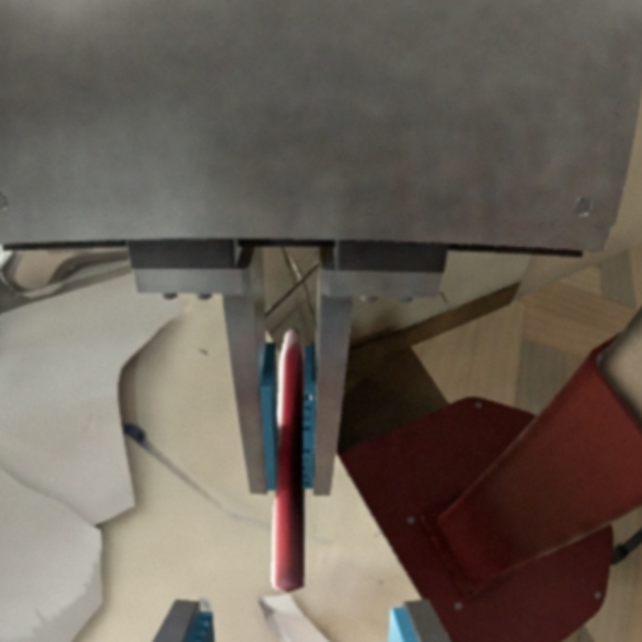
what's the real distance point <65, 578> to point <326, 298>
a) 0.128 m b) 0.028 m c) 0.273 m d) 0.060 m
c)
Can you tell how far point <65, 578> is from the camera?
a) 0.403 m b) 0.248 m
b)
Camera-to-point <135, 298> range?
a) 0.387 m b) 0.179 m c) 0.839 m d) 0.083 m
a)
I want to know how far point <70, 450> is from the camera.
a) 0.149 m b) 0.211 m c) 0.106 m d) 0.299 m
d)
